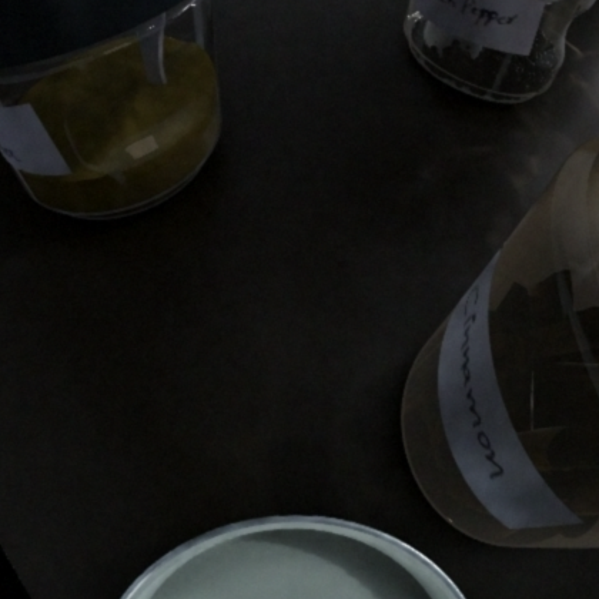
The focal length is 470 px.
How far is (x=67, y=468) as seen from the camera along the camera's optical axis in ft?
0.41

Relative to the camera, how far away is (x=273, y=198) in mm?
175

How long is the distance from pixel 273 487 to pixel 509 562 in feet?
0.26

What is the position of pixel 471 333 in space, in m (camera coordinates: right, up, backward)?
(0.035, -0.006, -0.091)

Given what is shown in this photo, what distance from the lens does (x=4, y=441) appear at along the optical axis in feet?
0.42

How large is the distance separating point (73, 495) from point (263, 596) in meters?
0.07

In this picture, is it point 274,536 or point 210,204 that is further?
point 210,204

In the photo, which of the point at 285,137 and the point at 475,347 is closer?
the point at 475,347

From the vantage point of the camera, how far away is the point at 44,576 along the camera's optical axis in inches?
4.30

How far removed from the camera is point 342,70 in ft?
0.71

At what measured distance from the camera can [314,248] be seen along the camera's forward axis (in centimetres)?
16.6

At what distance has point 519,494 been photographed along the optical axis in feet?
0.26

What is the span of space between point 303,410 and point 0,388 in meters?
0.10

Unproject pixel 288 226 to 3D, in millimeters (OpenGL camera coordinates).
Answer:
(-4, 26, -169)

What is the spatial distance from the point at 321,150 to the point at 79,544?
6.61 inches

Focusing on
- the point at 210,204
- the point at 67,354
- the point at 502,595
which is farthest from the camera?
the point at 210,204

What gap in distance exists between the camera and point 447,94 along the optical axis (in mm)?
214

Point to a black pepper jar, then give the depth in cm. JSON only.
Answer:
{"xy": [452, 27], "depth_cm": 18.5}
